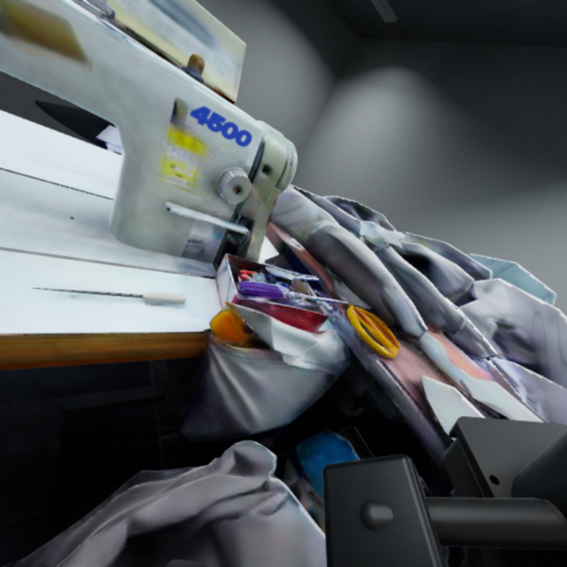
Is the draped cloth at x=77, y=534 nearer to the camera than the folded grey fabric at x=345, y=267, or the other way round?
The draped cloth
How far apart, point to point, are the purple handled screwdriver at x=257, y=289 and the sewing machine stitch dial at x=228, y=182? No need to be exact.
~14 centimeters
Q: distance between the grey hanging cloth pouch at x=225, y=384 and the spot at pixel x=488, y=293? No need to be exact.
~120 centimeters
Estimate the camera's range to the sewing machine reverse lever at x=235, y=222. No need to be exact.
~38 centimeters
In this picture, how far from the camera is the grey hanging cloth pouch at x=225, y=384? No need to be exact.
~31 centimeters
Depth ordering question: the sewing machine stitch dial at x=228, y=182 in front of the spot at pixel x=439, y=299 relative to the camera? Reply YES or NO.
YES
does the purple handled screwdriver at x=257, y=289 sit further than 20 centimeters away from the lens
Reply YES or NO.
YES
